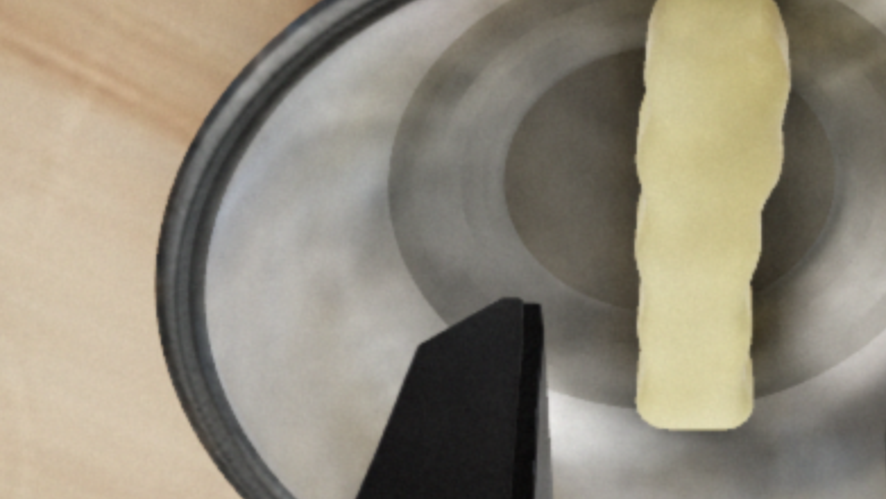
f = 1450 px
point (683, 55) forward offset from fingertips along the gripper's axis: 2 cm
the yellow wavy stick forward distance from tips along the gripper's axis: 2 cm
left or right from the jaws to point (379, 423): left
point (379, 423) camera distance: 17 cm
